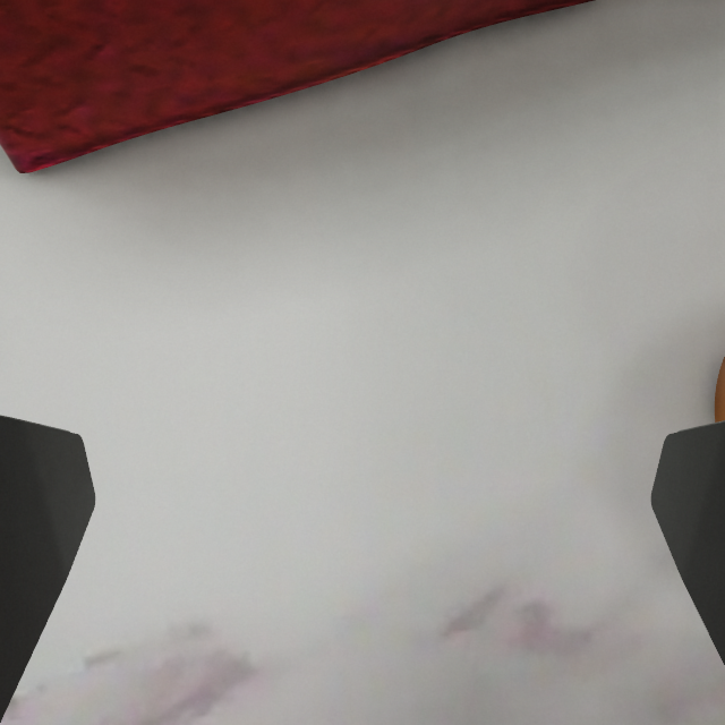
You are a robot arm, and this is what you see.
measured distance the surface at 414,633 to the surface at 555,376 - 0.089 metres
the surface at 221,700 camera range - 0.243 metres
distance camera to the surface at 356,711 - 0.242 metres
